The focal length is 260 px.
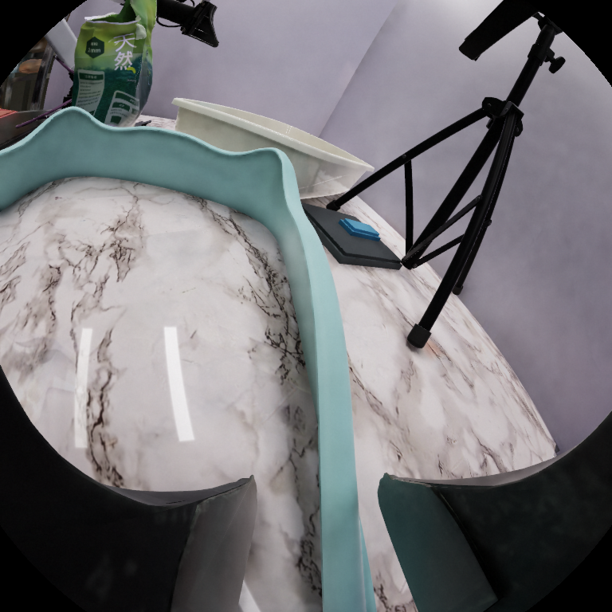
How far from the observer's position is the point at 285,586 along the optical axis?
62 millimetres

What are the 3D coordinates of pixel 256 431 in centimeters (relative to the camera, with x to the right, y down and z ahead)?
(-2.4, 6.2, 11.6)

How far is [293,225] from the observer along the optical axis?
213mm

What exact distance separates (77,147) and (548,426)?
759 millimetres

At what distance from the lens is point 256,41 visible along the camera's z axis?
0.524 meters

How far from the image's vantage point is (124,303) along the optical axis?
0.130 meters

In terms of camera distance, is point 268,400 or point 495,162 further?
point 495,162

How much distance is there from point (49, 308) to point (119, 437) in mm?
89

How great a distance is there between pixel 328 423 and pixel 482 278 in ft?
1.509

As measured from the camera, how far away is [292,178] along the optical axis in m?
0.199

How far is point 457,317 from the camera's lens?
1.153 ft

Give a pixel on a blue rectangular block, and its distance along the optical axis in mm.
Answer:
(355, 231), 336 mm

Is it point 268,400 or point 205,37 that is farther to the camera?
point 205,37

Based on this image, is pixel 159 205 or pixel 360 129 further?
pixel 360 129

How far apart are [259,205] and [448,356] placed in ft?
0.870

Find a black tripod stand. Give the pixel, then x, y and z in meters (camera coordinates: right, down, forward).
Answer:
[499, 111], at (0.242, -0.244, 0.194)

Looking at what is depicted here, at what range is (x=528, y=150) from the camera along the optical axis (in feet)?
0.958

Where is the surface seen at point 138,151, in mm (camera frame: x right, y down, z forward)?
(-180, -166, 203)

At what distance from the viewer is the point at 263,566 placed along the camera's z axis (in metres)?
0.067
